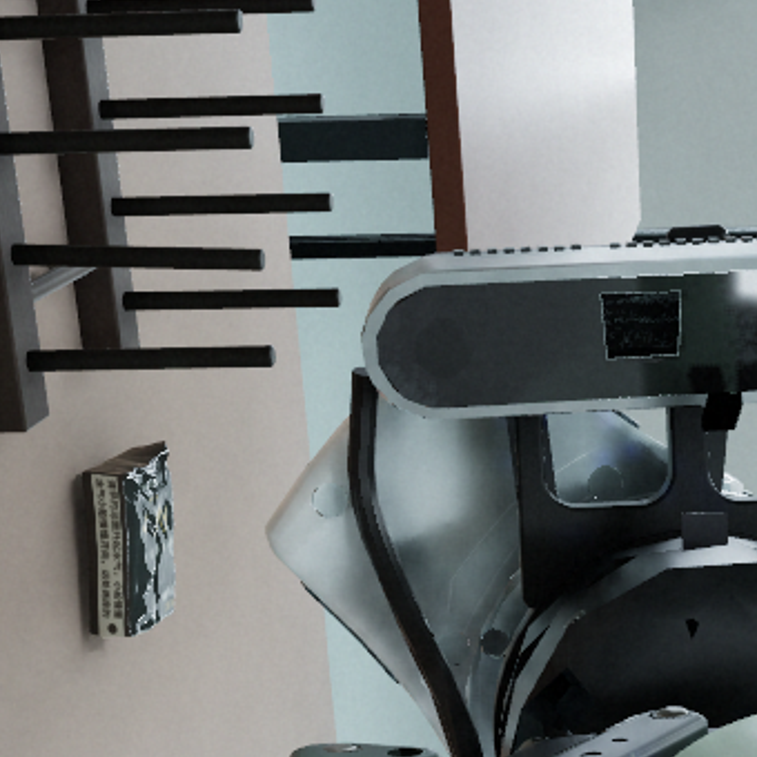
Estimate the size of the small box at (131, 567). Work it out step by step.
Actual size ≈ 8.3 cm
Endpoints: (126, 450), (134, 636)
Size in pixels = √((134 − 126)² + (636 − 450)²) = 186 px
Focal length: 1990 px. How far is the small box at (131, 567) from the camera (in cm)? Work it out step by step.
Distance from the camera = focal length × actual size / size in pixels = 1990 × 8.3 / 186 = 88.8 cm
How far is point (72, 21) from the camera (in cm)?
68.4
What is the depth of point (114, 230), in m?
0.820
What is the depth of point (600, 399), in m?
0.341
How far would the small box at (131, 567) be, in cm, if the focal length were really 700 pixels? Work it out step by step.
Distance from the camera = focal length × actual size / size in pixels = 700 × 8.3 / 186 = 31.2 cm
